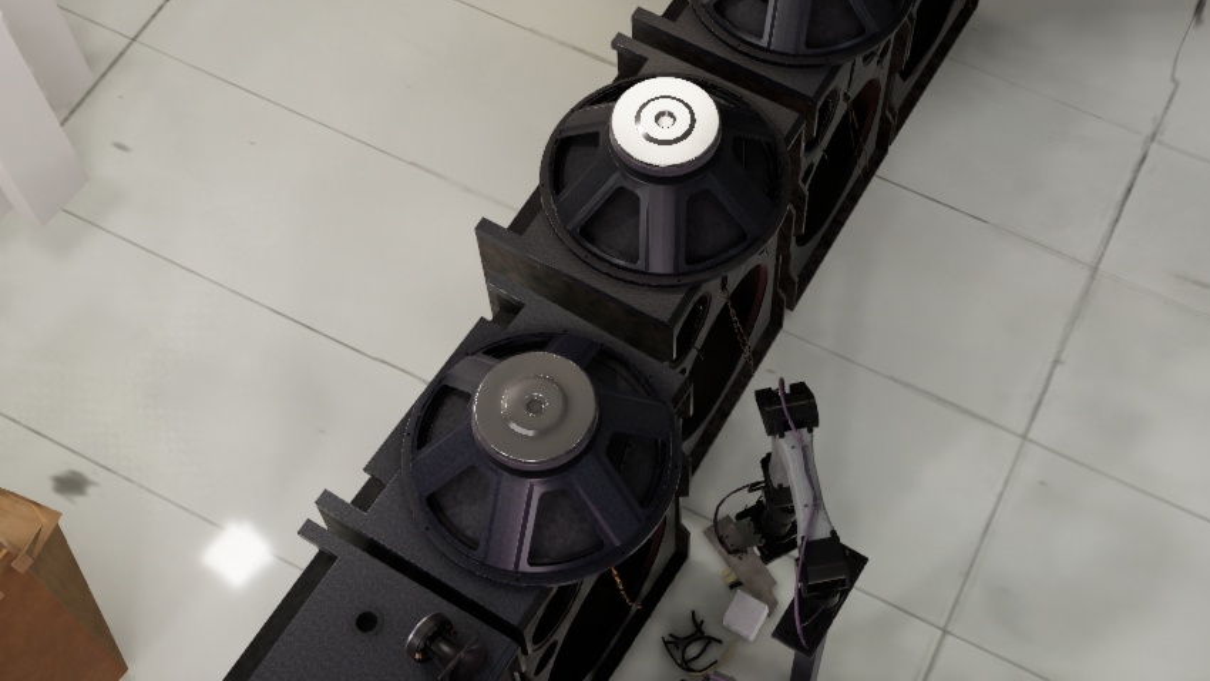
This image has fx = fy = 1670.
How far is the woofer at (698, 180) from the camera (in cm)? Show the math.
Real size ≈ 45.8 cm
Edges: (539, 180), (792, 180)
Apparent size = 792 - 539 = 253 px
Distance from the camera = focal length · real size / apparent size = 1670 · 45.8 / 253 = 302.3 cm
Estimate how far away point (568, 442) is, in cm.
256.3
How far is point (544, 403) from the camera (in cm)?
260.0
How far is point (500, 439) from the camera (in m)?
2.563
